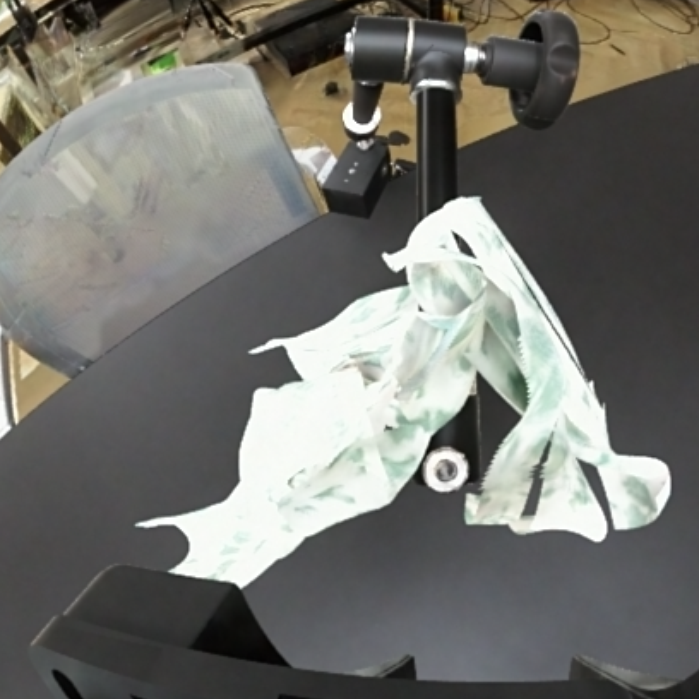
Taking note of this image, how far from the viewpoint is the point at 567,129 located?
0.488 meters

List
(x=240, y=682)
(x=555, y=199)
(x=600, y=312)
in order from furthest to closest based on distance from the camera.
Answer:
(x=555, y=199) > (x=600, y=312) > (x=240, y=682)

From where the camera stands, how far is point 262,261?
1.583 ft

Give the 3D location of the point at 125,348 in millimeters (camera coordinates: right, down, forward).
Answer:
(-220, -4, 477)

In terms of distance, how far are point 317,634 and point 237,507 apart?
0.150 m

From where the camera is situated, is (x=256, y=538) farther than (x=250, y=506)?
Yes

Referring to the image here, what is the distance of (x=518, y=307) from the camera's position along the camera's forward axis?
0.475 feet

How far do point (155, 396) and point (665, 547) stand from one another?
1.451 feet

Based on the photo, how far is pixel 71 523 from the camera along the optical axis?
41.7 centimetres

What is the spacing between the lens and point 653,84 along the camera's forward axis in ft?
1.655

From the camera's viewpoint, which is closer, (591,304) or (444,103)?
(444,103)

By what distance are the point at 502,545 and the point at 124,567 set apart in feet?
1.095

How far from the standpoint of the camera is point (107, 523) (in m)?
0.409

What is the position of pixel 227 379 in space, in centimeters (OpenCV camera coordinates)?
(-10.6, 2.4, 43.9)

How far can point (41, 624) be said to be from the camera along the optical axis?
384 millimetres

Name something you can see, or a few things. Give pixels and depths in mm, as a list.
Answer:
- white cloth (355, 357): 231 mm

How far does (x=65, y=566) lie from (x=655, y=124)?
75.7 centimetres

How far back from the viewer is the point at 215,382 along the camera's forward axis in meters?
0.440
